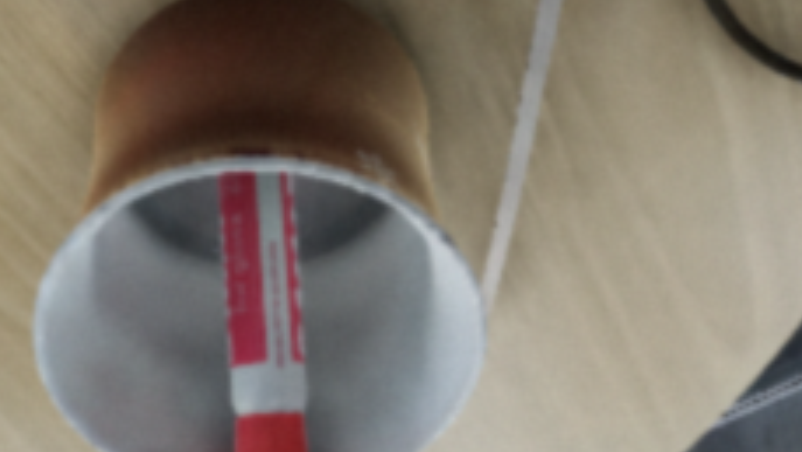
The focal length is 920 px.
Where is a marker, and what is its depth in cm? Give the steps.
Pixel: (246, 250)
Edges: (224, 295), (300, 289)
Apparent span = √((300 - 224)² + (295 - 289)²) = 76 px
Real span ≈ 1.7 cm
Depth = focal length × real span / apparent span = 920 × 1.7 / 76 = 20.6 cm
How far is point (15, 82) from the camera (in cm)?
24.4
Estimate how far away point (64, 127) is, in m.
0.254
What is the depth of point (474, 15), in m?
0.232
